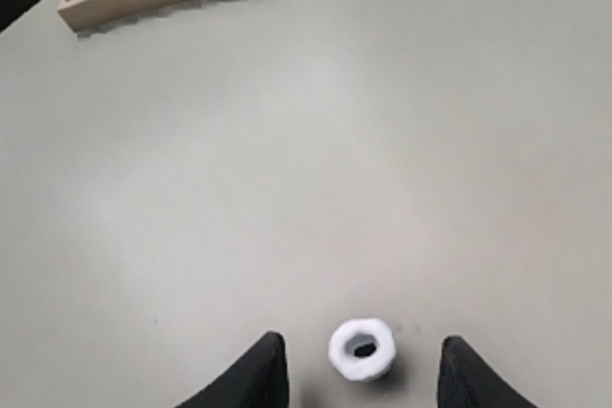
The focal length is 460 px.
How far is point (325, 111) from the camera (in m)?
0.163
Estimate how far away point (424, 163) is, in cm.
15.7
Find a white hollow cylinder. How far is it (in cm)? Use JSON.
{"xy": [377, 329], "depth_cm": 12.1}
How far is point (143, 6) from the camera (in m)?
0.177
